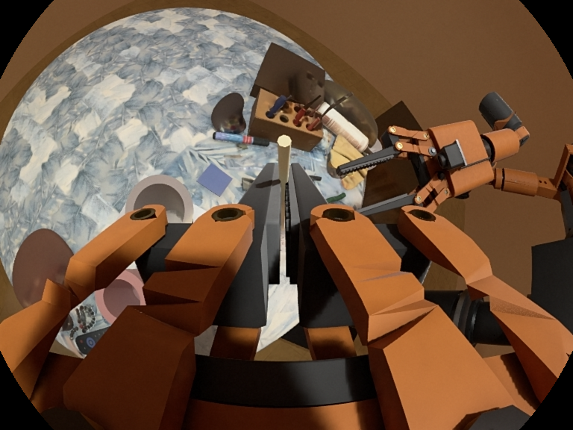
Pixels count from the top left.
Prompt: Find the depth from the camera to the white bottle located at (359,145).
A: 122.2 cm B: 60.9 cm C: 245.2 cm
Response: B

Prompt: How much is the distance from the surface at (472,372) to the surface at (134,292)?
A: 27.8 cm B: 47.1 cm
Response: B

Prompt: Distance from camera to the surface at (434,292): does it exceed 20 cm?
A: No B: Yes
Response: B

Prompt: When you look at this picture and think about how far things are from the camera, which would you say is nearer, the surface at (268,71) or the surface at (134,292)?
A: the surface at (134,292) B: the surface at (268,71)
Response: A

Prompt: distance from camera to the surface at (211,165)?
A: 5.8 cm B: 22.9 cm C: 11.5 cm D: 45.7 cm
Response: D

